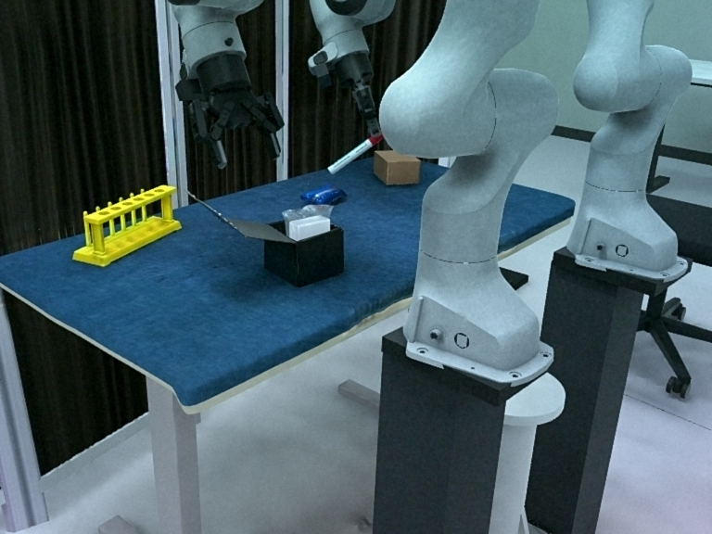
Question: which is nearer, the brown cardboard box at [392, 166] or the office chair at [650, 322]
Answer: the brown cardboard box

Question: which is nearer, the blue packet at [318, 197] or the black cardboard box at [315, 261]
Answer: the black cardboard box

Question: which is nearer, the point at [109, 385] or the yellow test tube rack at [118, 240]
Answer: the yellow test tube rack at [118, 240]

